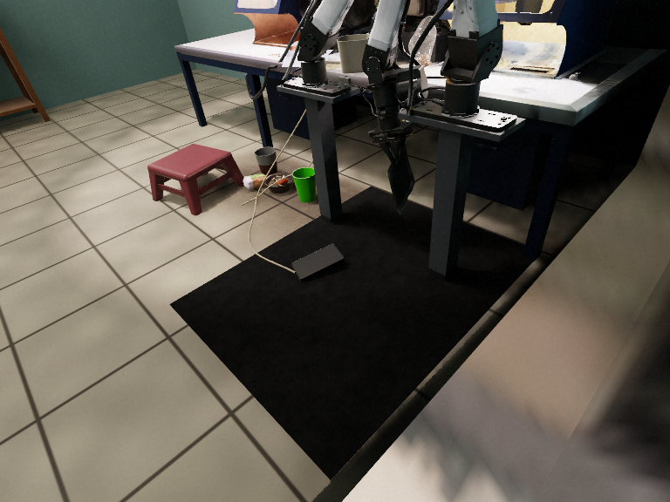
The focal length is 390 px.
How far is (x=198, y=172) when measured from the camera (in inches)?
52.55

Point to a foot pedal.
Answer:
(327, 259)

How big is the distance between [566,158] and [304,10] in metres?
1.119

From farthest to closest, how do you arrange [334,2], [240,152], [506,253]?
[240,152]
[506,253]
[334,2]

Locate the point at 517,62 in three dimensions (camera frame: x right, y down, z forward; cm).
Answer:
(57.6, -59.5, 122.4)

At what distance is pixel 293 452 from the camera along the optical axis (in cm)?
68.2

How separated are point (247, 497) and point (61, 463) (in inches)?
14.23

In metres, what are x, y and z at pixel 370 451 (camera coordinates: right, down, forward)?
(0.061, 0.347, 0.673)

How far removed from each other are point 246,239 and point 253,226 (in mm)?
72

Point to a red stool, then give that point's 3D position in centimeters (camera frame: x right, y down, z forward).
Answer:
(160, 173), at (-61.8, -27.3, 137.1)

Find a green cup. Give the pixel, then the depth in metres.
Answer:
[305, 190], 1.324 metres

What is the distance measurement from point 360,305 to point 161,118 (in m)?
1.946

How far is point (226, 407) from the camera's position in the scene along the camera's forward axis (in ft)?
2.505

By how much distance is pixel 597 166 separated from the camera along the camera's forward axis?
137.6 centimetres

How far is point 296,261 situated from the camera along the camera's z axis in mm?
1079

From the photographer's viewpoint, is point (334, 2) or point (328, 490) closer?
point (328, 490)

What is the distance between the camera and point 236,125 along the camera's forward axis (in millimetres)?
2077

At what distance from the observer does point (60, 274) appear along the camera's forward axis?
1.158m

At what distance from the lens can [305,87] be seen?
3.236 ft

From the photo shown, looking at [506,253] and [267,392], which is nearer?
[267,392]
